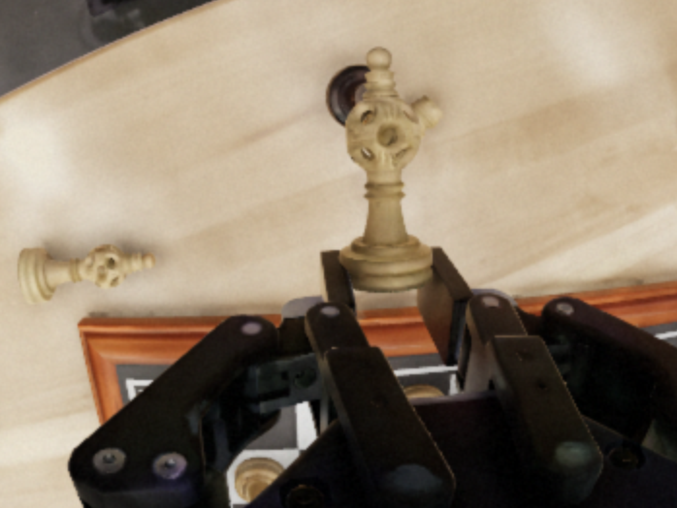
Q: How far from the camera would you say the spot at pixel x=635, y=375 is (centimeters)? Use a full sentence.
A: The range from the camera to the spot at pixel x=635, y=375 is 11.3 cm.
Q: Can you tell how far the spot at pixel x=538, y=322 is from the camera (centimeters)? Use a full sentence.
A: The spot at pixel x=538, y=322 appears at a camera distance of 12.8 cm.
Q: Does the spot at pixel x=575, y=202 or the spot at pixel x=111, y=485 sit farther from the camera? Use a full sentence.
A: In this photo, of the spot at pixel x=575, y=202 and the spot at pixel x=111, y=485, the more distant one is the spot at pixel x=575, y=202.
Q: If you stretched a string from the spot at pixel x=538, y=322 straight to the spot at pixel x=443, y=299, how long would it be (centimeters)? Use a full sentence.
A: Measured point to point, the spot at pixel x=538, y=322 and the spot at pixel x=443, y=299 are 2.8 cm apart.
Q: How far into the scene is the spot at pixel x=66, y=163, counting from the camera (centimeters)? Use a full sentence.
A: Along the camera's viewing axis, the spot at pixel x=66, y=163 is 22.9 cm out.
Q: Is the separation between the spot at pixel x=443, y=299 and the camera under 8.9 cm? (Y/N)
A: N.
